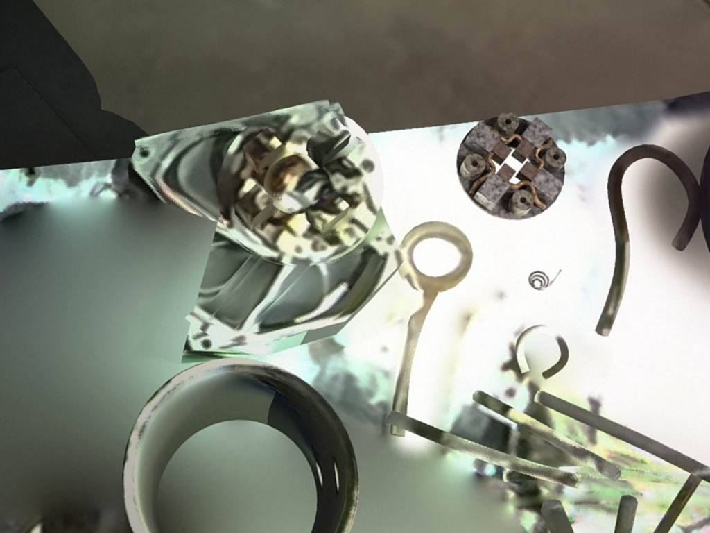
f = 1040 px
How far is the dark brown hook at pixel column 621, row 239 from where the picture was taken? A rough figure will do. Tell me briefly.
The camera is 22 inches from the dark brown hook at pixel column 621, row 239.
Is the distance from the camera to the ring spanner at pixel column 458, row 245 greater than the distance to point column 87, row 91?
no
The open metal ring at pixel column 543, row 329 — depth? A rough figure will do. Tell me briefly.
That's 22 inches.
